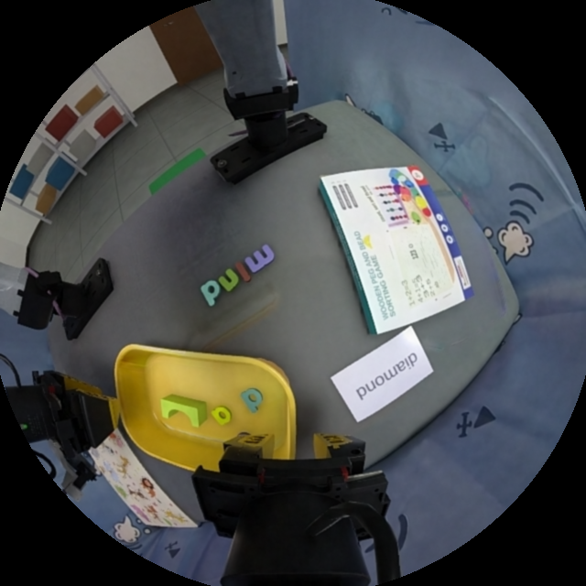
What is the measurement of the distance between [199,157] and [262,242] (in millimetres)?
701

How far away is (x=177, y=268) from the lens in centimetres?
27.5

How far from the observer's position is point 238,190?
0.948ft

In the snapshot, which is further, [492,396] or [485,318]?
[485,318]

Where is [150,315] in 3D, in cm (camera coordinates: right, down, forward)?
(-21.6, 3.4, 26.7)

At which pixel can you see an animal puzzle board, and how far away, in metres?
(138,471), 0.217 metres

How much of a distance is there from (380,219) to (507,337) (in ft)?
1.049

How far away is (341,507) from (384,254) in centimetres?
23.8

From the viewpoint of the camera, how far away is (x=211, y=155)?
0.308 metres

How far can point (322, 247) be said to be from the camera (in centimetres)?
26.7

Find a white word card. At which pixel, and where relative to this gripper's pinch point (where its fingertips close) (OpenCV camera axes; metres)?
(403,355), offset (0.141, -0.053, 0.078)

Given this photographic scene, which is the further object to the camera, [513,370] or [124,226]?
[124,226]

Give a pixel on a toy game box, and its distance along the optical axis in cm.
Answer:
(365, 206), 23.8 cm

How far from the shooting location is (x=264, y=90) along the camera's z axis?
0.142m

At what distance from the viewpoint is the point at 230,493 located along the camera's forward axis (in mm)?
64

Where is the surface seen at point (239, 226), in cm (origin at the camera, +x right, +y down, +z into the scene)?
(-7.5, -9.3, 27.8)

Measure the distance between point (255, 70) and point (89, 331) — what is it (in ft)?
1.605

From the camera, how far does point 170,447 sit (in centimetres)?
19.8

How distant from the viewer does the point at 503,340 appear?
23.1cm
